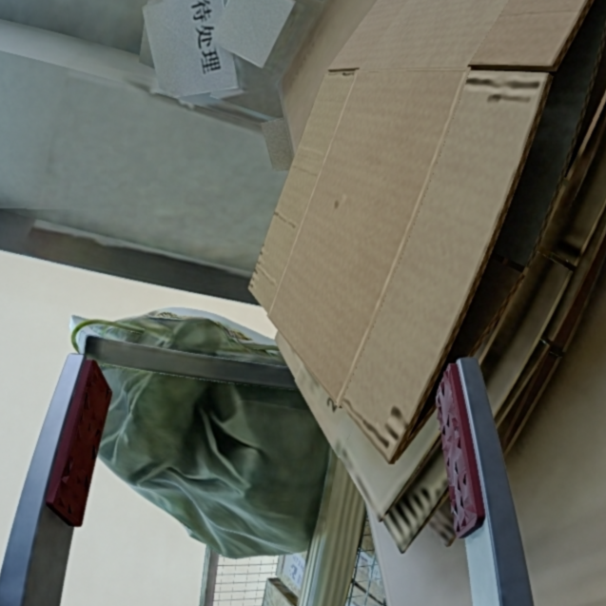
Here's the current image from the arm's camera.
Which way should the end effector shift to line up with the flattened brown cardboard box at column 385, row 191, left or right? right
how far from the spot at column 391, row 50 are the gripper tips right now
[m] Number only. 0.210
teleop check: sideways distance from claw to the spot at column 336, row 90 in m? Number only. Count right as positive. +0.027
